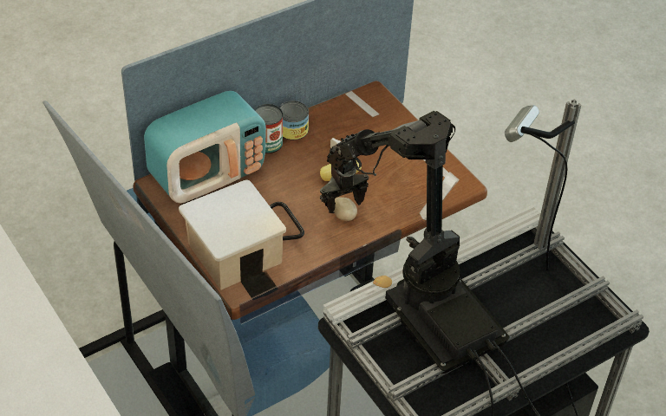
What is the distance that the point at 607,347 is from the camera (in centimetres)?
223.3

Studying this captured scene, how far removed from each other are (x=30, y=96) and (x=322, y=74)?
1328 mm

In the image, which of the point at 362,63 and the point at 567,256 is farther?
the point at 362,63

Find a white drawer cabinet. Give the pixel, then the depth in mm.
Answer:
(245, 222), 2243 mm

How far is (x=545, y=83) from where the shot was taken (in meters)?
3.695

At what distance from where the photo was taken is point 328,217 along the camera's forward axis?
2393 mm

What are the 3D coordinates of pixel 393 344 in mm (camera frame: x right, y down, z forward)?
(109, 248, 2222)

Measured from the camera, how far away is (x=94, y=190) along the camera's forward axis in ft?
8.273

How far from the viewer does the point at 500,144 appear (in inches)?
138.09

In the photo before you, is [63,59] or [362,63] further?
[63,59]

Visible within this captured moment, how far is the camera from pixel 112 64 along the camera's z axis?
12.105ft

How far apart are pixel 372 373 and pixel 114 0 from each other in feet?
7.003

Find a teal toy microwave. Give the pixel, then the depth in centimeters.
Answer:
(191, 140), 231.2 centimeters

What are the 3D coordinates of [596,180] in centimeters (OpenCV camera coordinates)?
(73.5, -7.6, 342.0)

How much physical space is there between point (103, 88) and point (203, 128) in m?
1.363

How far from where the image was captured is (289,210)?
2.346 meters

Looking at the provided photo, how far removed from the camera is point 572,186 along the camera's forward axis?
3400mm

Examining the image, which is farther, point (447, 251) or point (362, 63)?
point (362, 63)

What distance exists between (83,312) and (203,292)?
1013 mm
